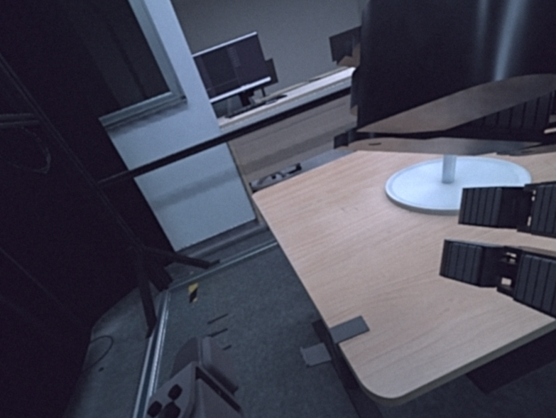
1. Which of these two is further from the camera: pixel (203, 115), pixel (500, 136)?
Pixel (203, 115).
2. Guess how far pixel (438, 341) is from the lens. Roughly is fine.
Approx. 9 inches.
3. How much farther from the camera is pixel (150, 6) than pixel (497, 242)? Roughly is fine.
Approx. 37 inches.
